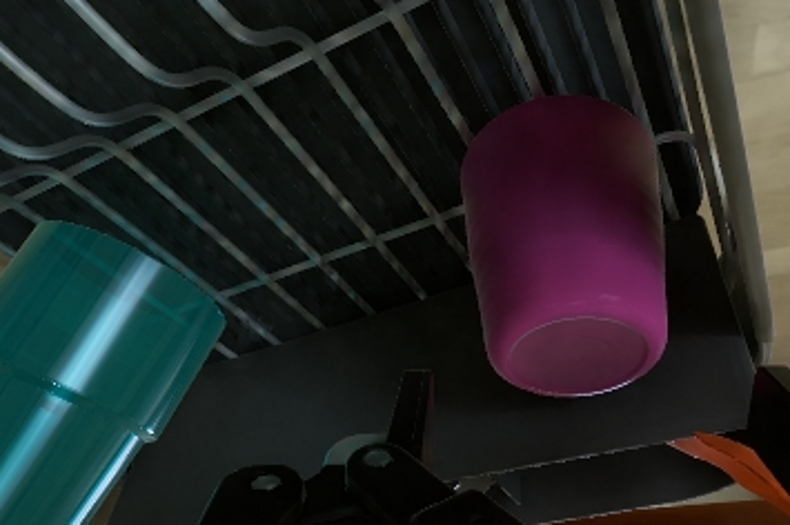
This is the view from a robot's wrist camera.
Cam view up-or-down from the tool axis for the purple cup at pixel (548,192): up
Vertical end effector aim correction toward the spot at (528,203) (wrist cam): up
sideways and up-down fingertip shift to the spot at (492,457) (mm; count right and up as positive): (-22, -54)
TCP lateral offset to the purple cup at pixel (548,192) (mm; positive means right): -6
wrist frame vert delta from the tool axis to the spot at (52,181) (mm; positive means up): 35
the spot at (52,181) left or right of hand: left
L/R of the spot at (528,203) w.r.t. gripper: left
